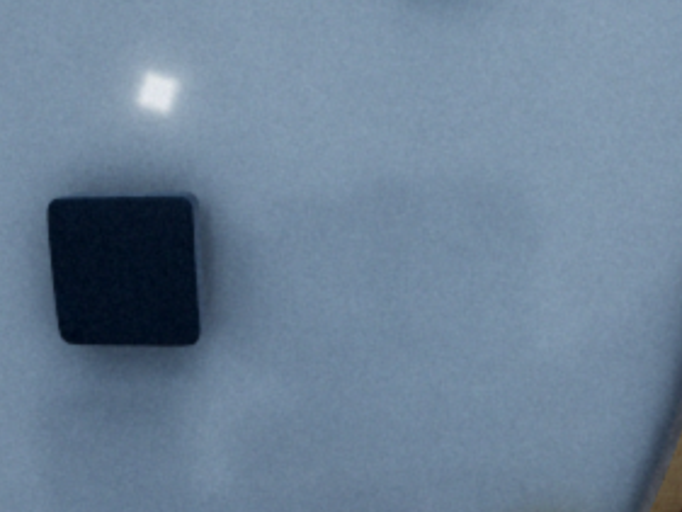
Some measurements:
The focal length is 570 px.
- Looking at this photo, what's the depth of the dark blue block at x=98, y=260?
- 11.0 cm.
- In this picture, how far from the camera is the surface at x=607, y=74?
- 12.9 cm.
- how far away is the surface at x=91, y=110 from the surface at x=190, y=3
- 3.3 cm.
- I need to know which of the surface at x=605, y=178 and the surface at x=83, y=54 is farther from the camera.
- The surface at x=605, y=178.
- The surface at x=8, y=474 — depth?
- 13.1 cm.
